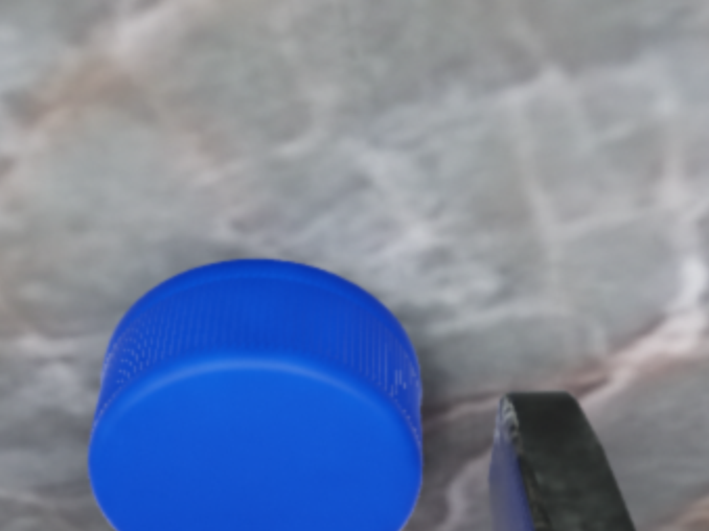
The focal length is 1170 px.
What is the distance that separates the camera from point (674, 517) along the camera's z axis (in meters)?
0.124

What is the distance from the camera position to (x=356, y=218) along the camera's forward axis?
0.330 feet

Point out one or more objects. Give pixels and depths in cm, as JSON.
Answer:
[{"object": "blue bottle cap", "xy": [291, 471], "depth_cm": 10.0}]

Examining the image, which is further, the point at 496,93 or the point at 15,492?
the point at 15,492

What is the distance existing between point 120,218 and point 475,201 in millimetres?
30

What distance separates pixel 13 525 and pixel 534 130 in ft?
0.229

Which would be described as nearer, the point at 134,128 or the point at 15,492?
the point at 134,128

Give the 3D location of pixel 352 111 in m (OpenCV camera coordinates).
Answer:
(0.000, -0.012, 0.094)

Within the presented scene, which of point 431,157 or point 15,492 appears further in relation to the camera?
point 15,492

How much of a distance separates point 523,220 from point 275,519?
3.4 centimetres

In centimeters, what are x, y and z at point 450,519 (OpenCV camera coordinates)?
(1.0, 2.7, 12.3)

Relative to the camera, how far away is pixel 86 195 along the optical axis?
0.324 ft

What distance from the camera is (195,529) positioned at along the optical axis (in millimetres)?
105

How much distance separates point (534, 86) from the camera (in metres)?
0.093

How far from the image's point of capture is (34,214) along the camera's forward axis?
100mm

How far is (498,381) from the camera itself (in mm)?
112

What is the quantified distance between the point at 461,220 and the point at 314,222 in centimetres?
1.3

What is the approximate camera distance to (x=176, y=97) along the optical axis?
0.093 metres
